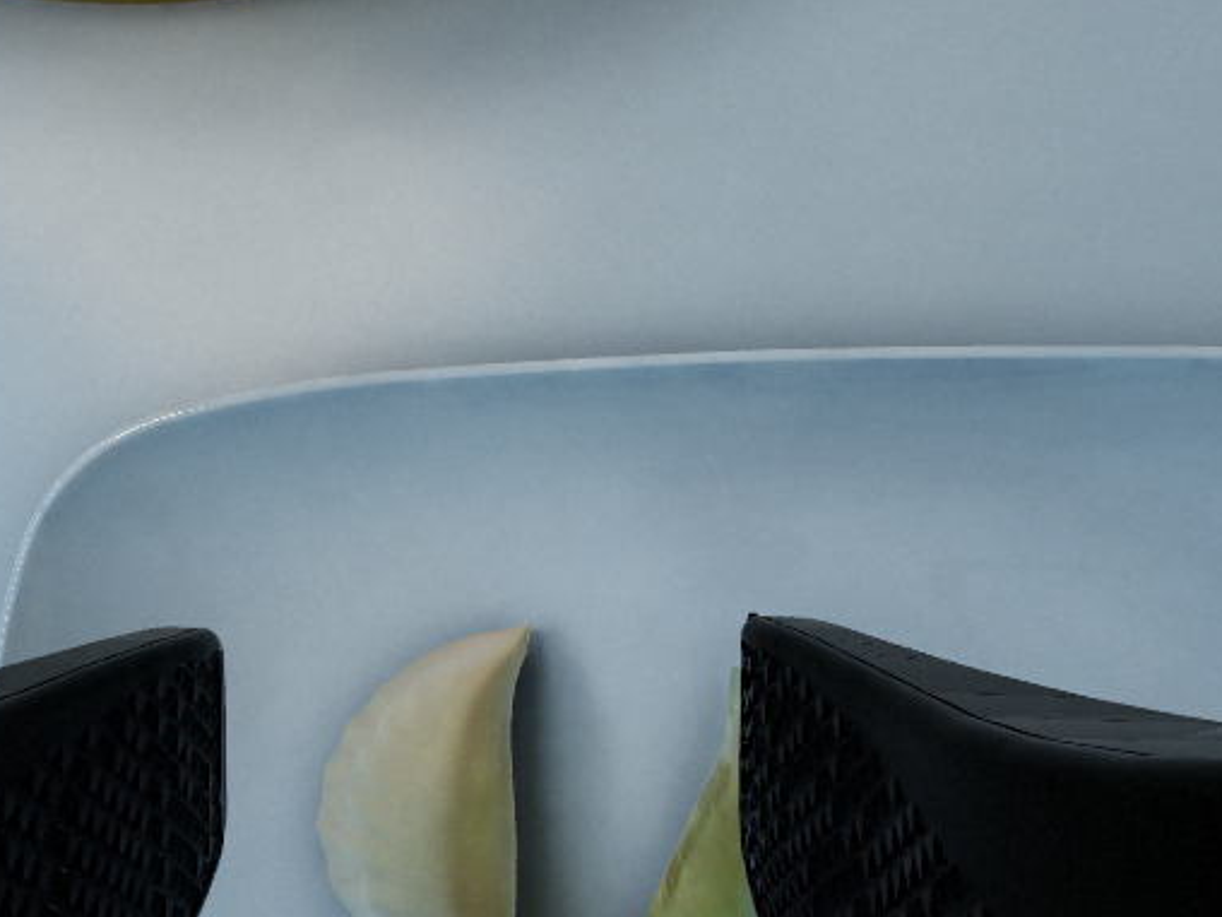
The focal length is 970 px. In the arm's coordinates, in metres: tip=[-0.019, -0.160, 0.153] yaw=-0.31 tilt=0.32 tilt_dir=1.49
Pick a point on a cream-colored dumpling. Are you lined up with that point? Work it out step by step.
Cream-colored dumpling: pixel (436, 790)
Spot straight below the gripper: (532, 679)
Gap right in the picture ≈ -0.012 m
Gap up in the picture ≈ -0.013 m
Picture right, in the arm's axes = (cos(yaw), sin(yaw)) = (cos(-0.31), sin(-0.31)) = (0.952, -0.305)
Picture up, in the arm's axes = (-sin(yaw), cos(yaw)) = (0.305, 0.952)
Move = gap right × picture right + gap up × picture up = -0.012 × (0.952, -0.305) + (-0.013) × (0.305, 0.952) = (-0.015, -0.009) m
New position = tip + move = (-0.019, -0.160) + (-0.015, -0.009) = (-0.034, -0.169) m
Length of the move = √((-0.015)² + (-0.009)²) = 0.017 m
Lined up (within 0.02 m)? 0.017 < 0.02, so yes
